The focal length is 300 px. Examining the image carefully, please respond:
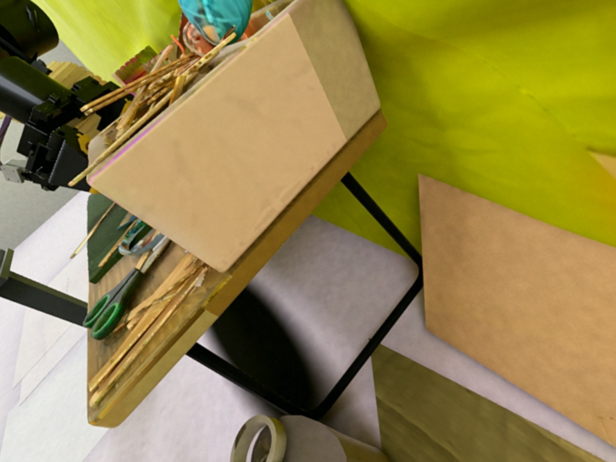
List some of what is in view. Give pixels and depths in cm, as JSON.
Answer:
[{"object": "green black scissors", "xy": [116, 307], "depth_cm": 27.0}, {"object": "cardboard sheet", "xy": [530, 276], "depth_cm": 24.2}, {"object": "craft stick", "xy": [165, 99], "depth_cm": 20.1}]

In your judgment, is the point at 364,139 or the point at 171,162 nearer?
the point at 171,162

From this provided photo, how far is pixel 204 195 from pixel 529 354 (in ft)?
1.06

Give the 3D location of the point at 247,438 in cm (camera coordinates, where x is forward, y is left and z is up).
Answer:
(30.0, 5.7, -20.5)

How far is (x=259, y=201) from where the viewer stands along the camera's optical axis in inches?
8.71

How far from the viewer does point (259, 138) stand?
20.5 cm

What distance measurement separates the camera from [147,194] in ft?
0.60

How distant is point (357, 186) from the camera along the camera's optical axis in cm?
32.2

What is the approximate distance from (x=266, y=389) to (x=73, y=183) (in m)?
0.27

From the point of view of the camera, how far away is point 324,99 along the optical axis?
0.22m

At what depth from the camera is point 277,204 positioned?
9.07 inches

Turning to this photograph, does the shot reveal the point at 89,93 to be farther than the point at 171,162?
Yes

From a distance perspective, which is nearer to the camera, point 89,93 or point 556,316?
point 556,316

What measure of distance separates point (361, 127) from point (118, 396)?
26.3cm

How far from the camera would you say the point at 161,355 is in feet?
0.71

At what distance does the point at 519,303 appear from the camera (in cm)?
25.8

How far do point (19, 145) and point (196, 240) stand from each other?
26.5 centimetres

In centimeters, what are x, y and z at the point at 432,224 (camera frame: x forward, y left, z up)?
(31.8, -14.1, 0.8)
